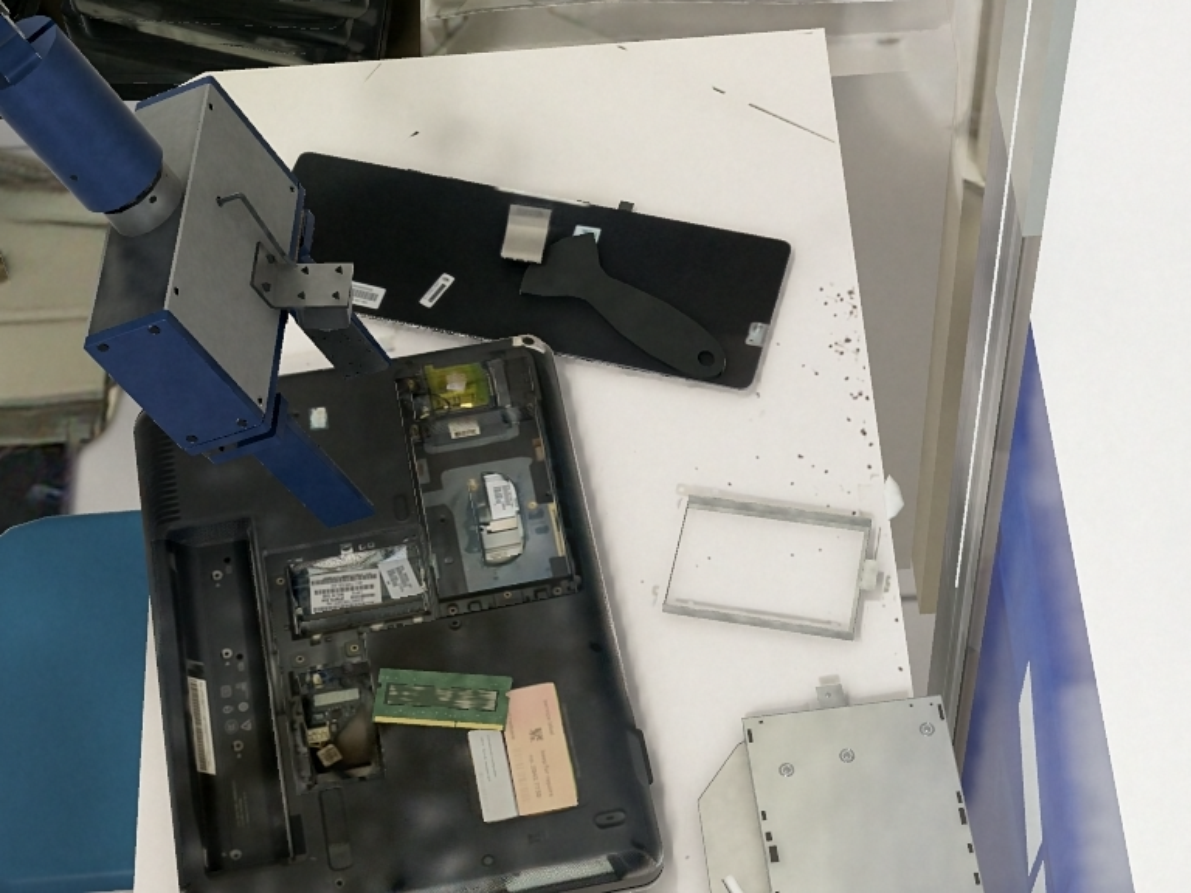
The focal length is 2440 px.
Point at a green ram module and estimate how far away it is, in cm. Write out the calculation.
Position in the image: (427, 709)
Opposite edges: (375, 694), (508, 704)
Size in pixels = sqrt((508 - 375)**2 + (704 - 694)**2) = 133 px
Physical size ~ 6.5 cm
Depth = focal length * physical size / size in pixels = 2440 * 6.5 / 133 = 119.2 cm
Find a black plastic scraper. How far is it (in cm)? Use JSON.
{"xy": [655, 327], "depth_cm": 133.2}
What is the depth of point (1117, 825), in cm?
91.3
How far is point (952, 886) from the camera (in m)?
1.139
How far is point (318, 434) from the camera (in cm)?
127.4
